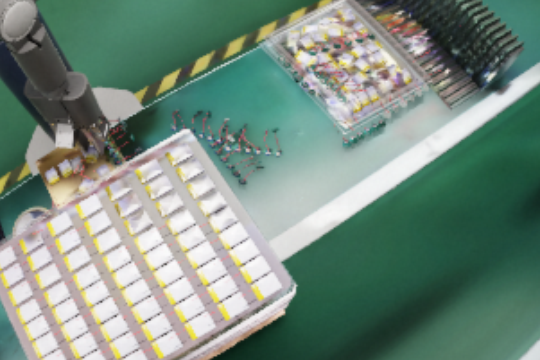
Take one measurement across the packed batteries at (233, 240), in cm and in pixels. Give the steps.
Actual size ≈ 13.0 cm
Edges: (204, 197), (269, 295)
Apparent size = √((269 − 204)² + (295 − 197)²) = 118 px
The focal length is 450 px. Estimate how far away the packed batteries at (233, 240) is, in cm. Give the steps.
Depth = focal length × actual size / apparent size = 450 × 13.0 / 118 = 49.6 cm
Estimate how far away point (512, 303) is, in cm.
69.3
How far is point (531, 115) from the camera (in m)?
0.788
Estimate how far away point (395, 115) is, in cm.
79.3
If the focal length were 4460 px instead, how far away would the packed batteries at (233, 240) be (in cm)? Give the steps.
Depth = focal length × actual size / apparent size = 4460 × 13.0 / 118 = 491.4 cm
